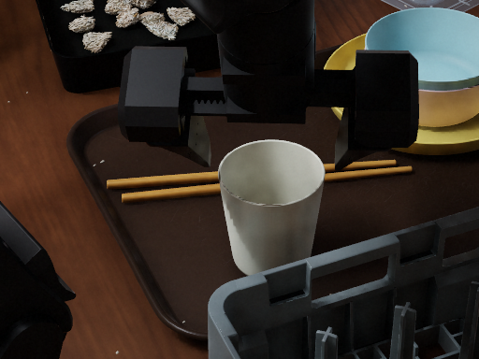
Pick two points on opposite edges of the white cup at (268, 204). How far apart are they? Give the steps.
Real size ≈ 7.0 cm
Opposite edges: (224, 213), (321, 195)
Apparent size = √((321 - 224)² + (213 - 195)²) = 99 px
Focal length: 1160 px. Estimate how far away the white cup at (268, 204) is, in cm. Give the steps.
Distance = focal length · real size / apparent size = 1160 · 7.0 / 99 = 82.0 cm
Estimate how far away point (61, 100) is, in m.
1.055
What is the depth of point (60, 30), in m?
1.144
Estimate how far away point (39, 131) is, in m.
1.018
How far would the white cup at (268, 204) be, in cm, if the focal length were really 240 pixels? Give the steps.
Distance = focal length · real size / apparent size = 240 · 7.0 / 99 = 17.0 cm
